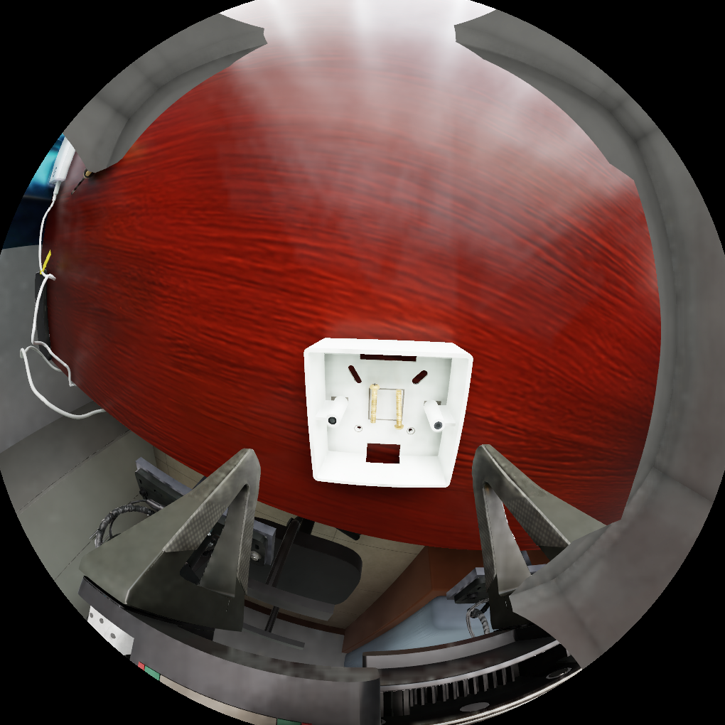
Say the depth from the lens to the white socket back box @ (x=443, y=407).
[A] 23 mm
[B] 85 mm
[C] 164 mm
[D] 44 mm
C

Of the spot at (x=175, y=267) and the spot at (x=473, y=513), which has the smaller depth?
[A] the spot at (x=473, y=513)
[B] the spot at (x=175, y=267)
B

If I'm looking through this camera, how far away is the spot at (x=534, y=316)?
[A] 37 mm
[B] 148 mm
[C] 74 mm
B

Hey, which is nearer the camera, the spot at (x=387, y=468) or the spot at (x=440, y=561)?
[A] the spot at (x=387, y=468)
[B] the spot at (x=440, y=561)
A

